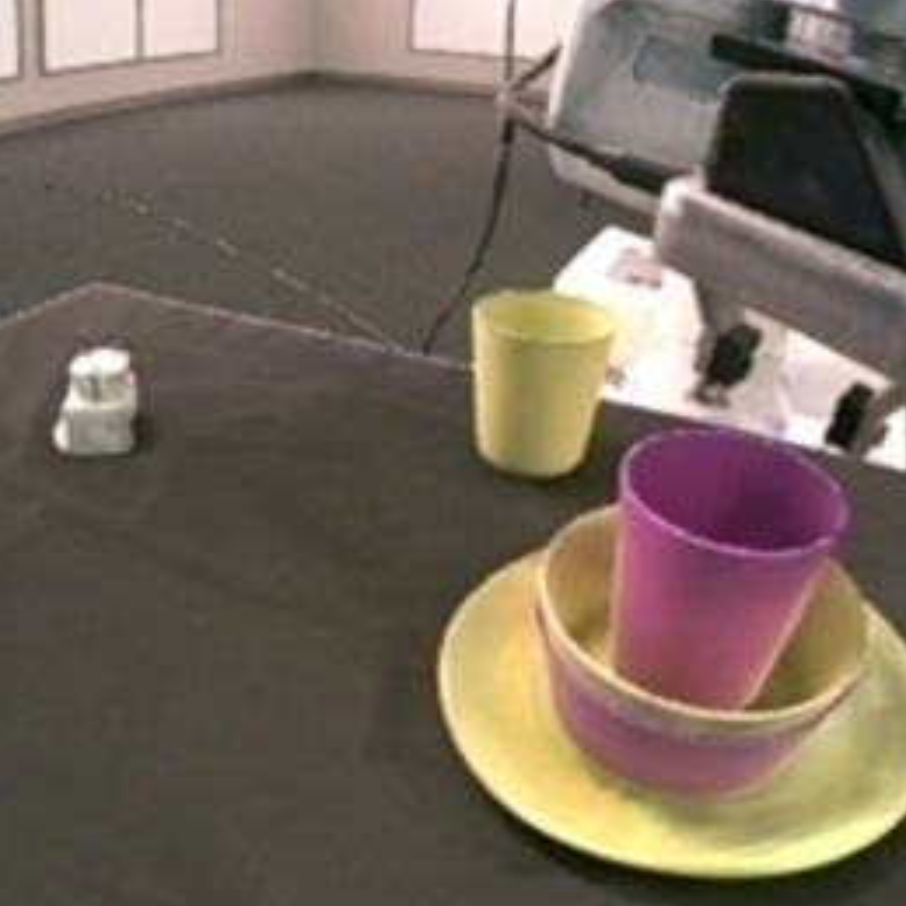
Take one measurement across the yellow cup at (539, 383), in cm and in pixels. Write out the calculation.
Real size ≈ 6.4 cm
Opposite edges: (476, 383), (601, 383)
Apparent size = 601 − 476 = 125 px
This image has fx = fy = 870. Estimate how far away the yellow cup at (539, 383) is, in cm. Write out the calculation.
Distance from the camera = focal length × real size ÷ apparent size = 870 × 6.4 ÷ 125 = 44.5 cm
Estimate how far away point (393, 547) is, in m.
0.399
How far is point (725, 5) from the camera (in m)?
0.202
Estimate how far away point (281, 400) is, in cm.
53.4
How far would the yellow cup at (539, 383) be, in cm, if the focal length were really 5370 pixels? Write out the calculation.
Distance from the camera = focal length × real size ÷ apparent size = 5370 × 6.4 ÷ 125 = 274.9 cm
